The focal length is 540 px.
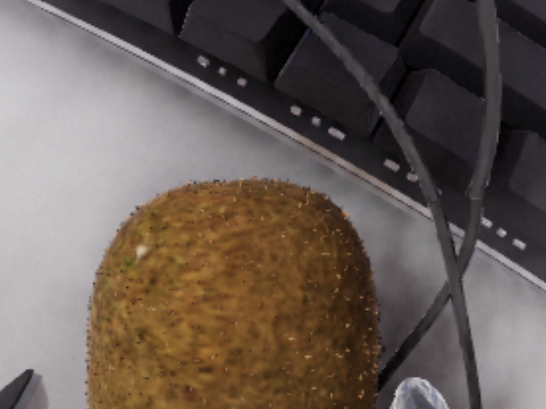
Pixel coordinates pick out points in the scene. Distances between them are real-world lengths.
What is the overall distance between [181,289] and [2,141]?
86 millimetres

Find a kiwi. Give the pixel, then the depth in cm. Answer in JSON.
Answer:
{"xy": [273, 311], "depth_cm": 7.8}

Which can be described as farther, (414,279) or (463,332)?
(414,279)

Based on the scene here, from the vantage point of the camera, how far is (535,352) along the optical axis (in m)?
0.130

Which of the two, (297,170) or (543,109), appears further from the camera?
(297,170)

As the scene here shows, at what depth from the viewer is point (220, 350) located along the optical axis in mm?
76

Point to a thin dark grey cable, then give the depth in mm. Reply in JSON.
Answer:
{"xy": [485, 161], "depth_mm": 81}

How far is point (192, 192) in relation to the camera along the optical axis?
3.57 inches

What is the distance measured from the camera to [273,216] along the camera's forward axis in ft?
0.279

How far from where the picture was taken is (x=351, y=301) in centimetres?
8.5

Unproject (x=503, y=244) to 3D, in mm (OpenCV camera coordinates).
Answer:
(50, 8, 110)

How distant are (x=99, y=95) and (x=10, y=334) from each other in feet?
0.221

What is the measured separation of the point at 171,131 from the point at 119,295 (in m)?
0.062

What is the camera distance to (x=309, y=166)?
0.136 meters

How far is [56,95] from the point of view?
137 millimetres

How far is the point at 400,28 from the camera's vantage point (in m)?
0.108

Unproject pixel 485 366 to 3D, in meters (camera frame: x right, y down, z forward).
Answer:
(0.056, 0.042, 0.129)
